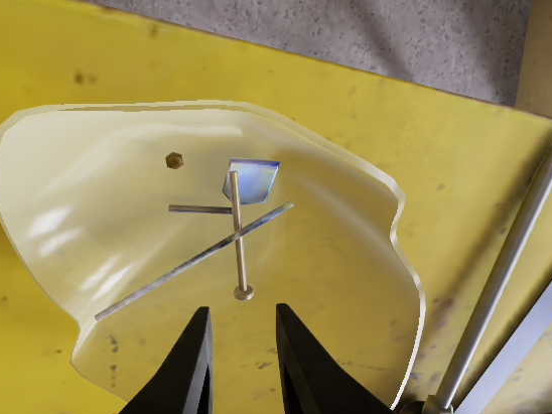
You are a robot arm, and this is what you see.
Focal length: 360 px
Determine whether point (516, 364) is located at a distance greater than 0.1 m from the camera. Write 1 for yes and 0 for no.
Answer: 1
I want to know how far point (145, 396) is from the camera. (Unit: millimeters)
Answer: 60 mm.
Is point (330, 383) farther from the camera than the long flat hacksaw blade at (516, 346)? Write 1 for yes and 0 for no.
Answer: 0
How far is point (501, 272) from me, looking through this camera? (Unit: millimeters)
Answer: 156 mm.
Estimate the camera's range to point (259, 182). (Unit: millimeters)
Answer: 116 mm.
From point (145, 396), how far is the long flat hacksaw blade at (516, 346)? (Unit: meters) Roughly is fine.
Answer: 0.18 m.
